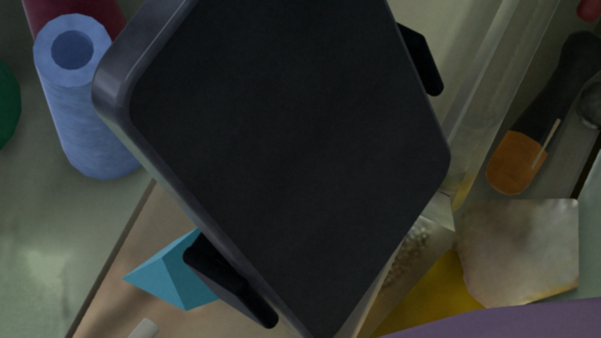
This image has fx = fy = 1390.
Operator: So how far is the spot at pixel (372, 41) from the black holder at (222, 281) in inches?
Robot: 3.0
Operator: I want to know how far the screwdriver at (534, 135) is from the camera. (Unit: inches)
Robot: 26.2
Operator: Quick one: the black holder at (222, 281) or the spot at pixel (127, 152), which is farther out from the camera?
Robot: spot at pixel (127, 152)
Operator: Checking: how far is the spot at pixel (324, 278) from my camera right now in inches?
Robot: 16.4
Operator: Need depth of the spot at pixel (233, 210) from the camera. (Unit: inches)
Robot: 14.0
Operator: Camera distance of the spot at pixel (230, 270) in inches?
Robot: 15.0
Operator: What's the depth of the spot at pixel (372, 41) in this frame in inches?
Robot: 14.7
